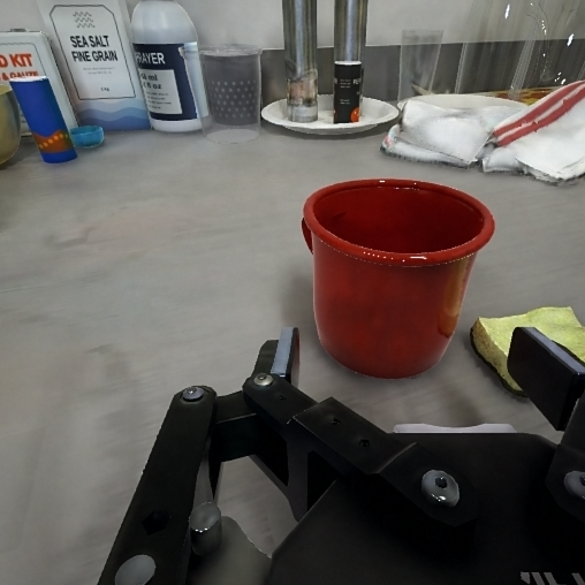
Is it the case that the clear drinking glass @ (416, 78) is closer to the camera than the spray bottle @ (159, 27)? Yes or no?
=> no
How far back is the clear plastic container @ (225, 114) relative to pixel (20, 390), as seen by the camera? Answer in a sentence.
=> Along the optical axis, the clear plastic container @ (225, 114) is offset behind pixel (20, 390) by 33 centimetres.
Estimate the extra distance from the camera to pixel (234, 24) compared with the white towel @ (425, 131). Answer in a sentence.
=> Relative to the camera, pixel (234, 24) is deeper than the white towel @ (425, 131) by 20 centimetres.
Is it the steel grinder @ (352, 0) or the red mug @ (364, 234) that's farther from the camera? Answer in a sentence.
=> Measured from the camera, the farther of the steel grinder @ (352, 0) and the red mug @ (364, 234) is the steel grinder.
Would you say pixel (189, 440) is behind pixel (355, 142), depth-wise, from the camera's view? Yes or no?
=> no
Less than 5.9 centimetres between the lens and pixel (523, 366)? Yes or no?
=> no
Checking: how far is pixel (240, 405) from my camera right now? Answer in a sentence.
=> Pixel (240, 405) appears at a camera distance of 11 centimetres.
